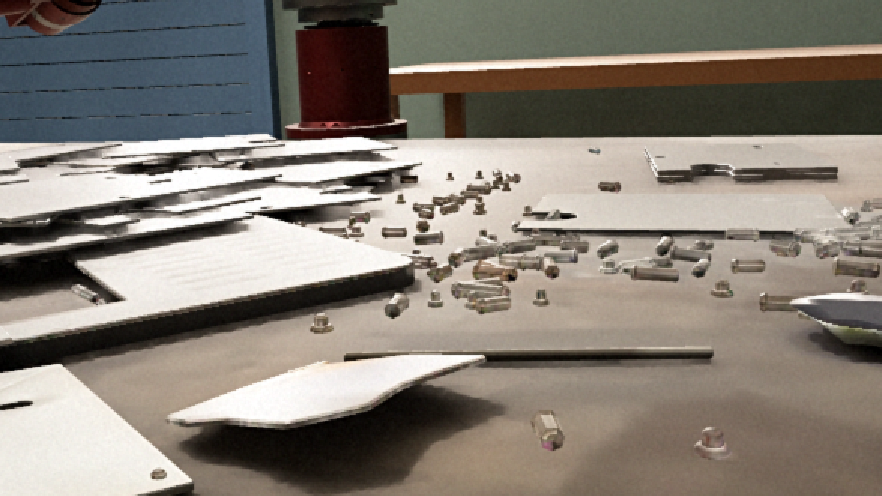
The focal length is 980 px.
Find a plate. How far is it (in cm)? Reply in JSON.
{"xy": [30, 206], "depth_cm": 25.3}
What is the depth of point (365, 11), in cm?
101.7
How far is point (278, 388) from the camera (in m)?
0.14
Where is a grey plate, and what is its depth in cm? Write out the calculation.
Location: (615, 214)
Edges: (532, 214), (839, 214)
Size in the image = 839 − 532 = 307 px
True size ≈ 8.3 cm
Depth = focal length × true size / size in the image = 980 × 8.3 / 307 = 26.5 cm
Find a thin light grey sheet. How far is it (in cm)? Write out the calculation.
Location: (322, 384)
Edges: (178, 425), (483, 355)
Size in the image = √((483 − 178)² + (425 − 355)²) = 313 px
True size ≈ 4.4 cm
Depth = focal length × true size / size in the image = 980 × 4.4 / 313 = 13.8 cm
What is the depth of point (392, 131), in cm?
103.6
